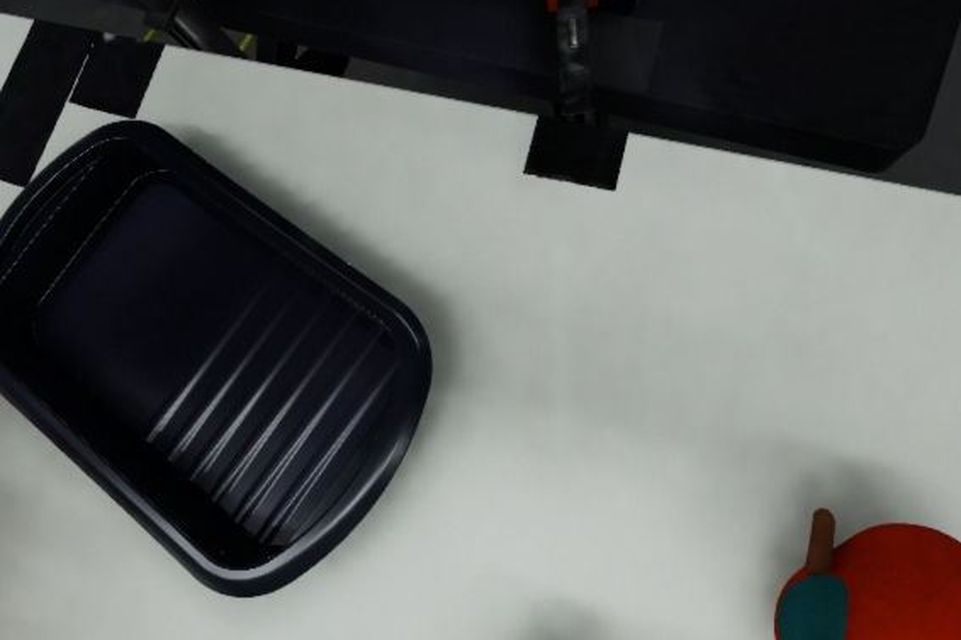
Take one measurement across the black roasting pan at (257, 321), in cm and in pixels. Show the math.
Physical size: about 15.2 cm
Opposite edges: (83, 470), (306, 234)
Apparent size = sqrt((306 - 83)^2 + (470 - 234)^2) = 325 px
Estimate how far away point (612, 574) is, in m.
0.24
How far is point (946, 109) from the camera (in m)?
1.02
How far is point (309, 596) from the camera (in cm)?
25.2
